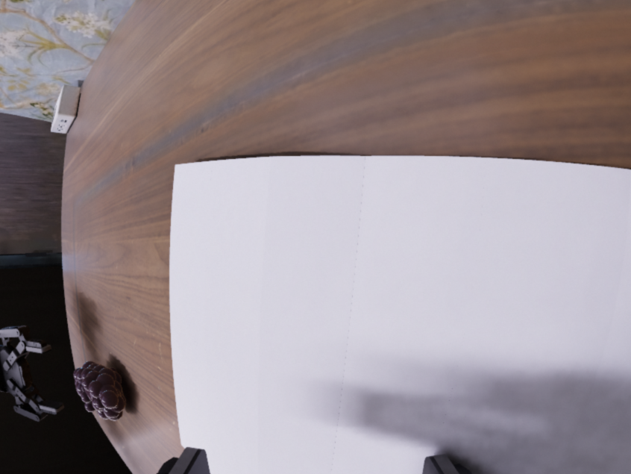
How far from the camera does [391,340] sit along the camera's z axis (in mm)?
121

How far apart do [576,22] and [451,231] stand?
0.284 ft

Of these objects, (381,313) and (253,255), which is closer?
(381,313)

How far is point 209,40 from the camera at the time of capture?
21.2 centimetres

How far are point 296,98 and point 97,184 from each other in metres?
0.390

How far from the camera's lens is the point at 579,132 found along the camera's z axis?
7.9cm

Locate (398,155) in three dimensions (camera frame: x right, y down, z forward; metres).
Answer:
(0.031, -0.030, 0.122)

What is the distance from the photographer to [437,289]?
10.9 cm

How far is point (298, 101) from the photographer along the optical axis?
0.154 meters

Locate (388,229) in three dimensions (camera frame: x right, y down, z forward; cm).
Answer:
(2.6, -0.3, 12.2)

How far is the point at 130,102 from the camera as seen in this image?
1.062ft

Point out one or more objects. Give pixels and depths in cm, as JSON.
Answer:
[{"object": "dark purple grapes", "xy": [94, 381], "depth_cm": 31.8}, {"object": "white power strip", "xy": [70, 92], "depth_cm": 57.0}]

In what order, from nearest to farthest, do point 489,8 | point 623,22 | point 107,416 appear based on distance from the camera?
1. point 623,22
2. point 489,8
3. point 107,416

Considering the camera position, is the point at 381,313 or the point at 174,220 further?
the point at 174,220

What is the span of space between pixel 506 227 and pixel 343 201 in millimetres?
63

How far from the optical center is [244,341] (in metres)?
0.166

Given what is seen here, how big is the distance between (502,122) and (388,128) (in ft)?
0.143

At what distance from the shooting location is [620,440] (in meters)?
0.062
